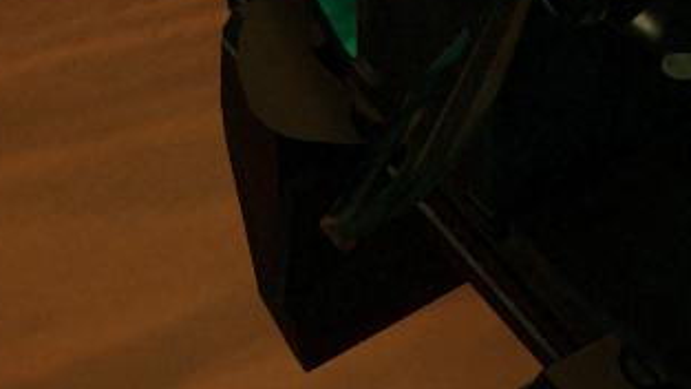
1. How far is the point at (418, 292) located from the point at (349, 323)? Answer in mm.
11 mm
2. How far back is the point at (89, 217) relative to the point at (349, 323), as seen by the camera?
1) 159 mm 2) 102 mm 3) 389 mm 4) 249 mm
2
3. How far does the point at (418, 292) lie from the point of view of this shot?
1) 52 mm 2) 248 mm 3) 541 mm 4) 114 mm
3
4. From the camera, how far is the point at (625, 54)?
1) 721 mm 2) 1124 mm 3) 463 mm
3
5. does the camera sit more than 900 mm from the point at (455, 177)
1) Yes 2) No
2
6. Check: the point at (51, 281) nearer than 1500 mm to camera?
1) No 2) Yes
2
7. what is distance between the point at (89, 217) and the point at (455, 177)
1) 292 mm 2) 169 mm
2
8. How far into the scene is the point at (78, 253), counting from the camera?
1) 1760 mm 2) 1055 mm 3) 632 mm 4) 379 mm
3
